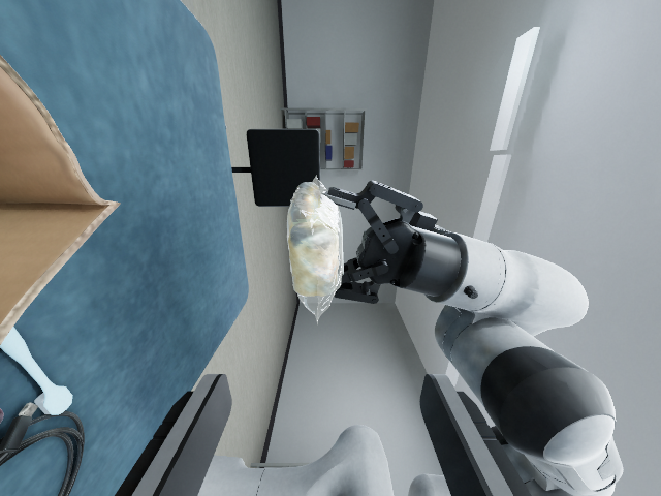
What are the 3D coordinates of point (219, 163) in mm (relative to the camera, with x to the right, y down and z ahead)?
(-285, -216, 563)

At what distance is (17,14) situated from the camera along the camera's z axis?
199 millimetres

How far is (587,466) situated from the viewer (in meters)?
0.215

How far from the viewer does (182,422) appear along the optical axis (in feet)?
0.224

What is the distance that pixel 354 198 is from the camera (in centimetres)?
22.8

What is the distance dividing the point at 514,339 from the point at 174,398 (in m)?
0.539

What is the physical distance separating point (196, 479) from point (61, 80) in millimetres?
384

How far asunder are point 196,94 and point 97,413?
22.23 inches

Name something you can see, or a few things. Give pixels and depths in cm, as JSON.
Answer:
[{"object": "toothbrush", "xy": [51, 400], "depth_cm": 21.1}, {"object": "bread snack", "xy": [304, 233], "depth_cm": 17.1}, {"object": "cable", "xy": [21, 427], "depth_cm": 19.1}]

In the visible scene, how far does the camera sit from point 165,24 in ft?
1.242

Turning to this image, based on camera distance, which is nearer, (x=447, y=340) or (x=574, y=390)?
(x=574, y=390)

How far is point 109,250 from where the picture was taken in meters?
0.282

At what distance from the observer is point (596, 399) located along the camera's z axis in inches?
7.17

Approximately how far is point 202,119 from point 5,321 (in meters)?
0.538

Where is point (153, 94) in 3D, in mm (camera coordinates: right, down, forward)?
(-284, -246, 352)

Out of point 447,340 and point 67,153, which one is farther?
point 447,340

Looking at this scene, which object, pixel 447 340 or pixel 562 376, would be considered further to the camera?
pixel 447 340

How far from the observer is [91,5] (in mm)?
260
